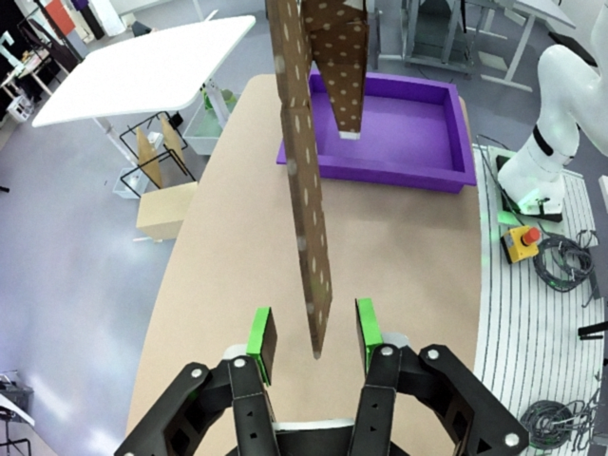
Checking: how far is the spot at 152,384 from my camera right now (centimetres)?
43.2 cm
Checking: how far is the emergency stop button near 516,252 from my camera right now (centimetres)?
53.9 cm
Checking: how far is the shirt near 337,57 from my camera right now (centimetres)?
34.0 cm
Checking: how far is the spot at 524,237 from my camera right now (centimetres)?
52.4 cm
Checking: how far is the spot at 209,354 from my camera right now (centimetres)?
45.0 cm
